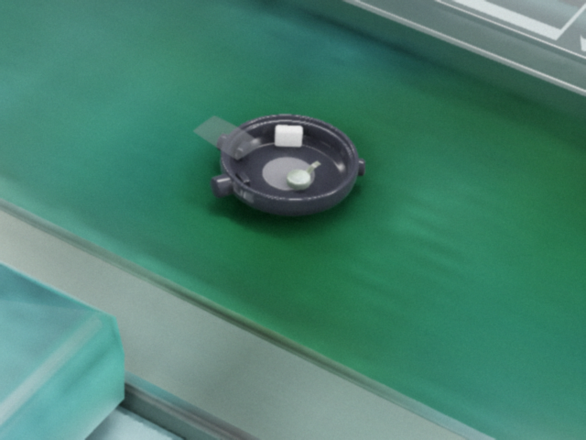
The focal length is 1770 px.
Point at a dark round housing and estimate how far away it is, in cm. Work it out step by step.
Location: (284, 146)
Opposite edges: (220, 166), (365, 162)
Span in pixels = √((365 - 220)² + (166 - 162)²) = 145 px
Physical span ≈ 4.8 cm
Depth = focal length · physical span / span in pixels = 1770 · 4.8 / 145 = 58.6 cm
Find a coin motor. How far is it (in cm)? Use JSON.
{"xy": [300, 180], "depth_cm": 57.4}
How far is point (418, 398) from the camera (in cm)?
51.3
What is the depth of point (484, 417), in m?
0.508
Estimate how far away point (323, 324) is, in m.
0.533
